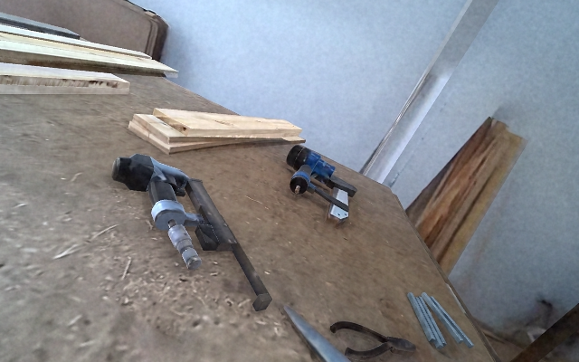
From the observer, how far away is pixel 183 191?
0.51 m

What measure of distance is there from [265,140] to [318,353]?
0.90m

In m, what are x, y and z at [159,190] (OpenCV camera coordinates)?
(-0.227, 0.017, 0.447)

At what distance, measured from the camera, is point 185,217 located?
426 mm

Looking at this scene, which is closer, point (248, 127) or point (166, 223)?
point (166, 223)

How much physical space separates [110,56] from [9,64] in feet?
2.07

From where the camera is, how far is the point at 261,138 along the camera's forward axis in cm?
112.0

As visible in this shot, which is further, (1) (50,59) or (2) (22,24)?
(2) (22,24)

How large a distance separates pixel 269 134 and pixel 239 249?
0.82m

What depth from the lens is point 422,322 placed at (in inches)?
19.48

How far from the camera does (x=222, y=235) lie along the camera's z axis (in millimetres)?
437

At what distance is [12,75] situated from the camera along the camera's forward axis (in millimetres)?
573

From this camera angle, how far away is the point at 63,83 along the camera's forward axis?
69.3 cm

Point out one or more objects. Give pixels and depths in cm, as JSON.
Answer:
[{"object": "pneumatic nail gun", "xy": [134, 171], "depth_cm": 46.0}, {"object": "blue nail gun", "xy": [306, 166], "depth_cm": 91.9}, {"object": "long pale wooden board", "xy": [181, 119], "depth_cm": 74.3}]

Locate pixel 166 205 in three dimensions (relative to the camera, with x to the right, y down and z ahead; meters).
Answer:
(-0.200, 0.040, 0.414)

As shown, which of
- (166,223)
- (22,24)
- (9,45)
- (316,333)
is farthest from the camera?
(22,24)

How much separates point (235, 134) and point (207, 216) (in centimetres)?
51.8

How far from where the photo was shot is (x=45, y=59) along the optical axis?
802mm
